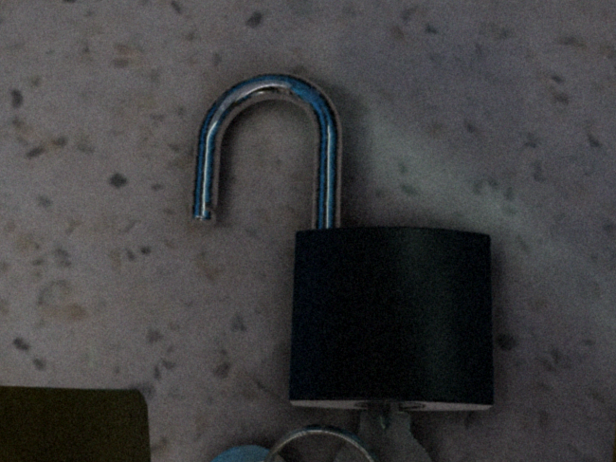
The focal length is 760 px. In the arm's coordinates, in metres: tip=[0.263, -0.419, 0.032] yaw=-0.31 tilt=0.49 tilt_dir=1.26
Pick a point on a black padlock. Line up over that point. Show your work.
Black padlock: pixel (402, 320)
Spot straight below the gripper: (370, 459)
Offset right in the picture ≈ 0.005 m
Offset up in the picture ≈ 0.020 m
Picture right, in the arm's axes = (cos(yaw), sin(yaw)) = (cos(-0.31), sin(-0.31)) = (0.952, -0.305)
Picture up, in the arm's axes = (-sin(yaw), cos(yaw)) = (0.305, 0.952)
Move = offset right × picture right + offset up × picture up = 0.005 × (0.952, -0.305) + 0.020 × (0.305, 0.952) = (0.011, 0.018) m
New position = tip + move = (0.263, -0.419) + (0.011, 0.018) = (0.274, -0.401) m
Length of the move = √(0.011² + 0.018²) = 0.021 m
Lined up before the move (within 0.02 m)? 0.021 ≥ 0.02, so no
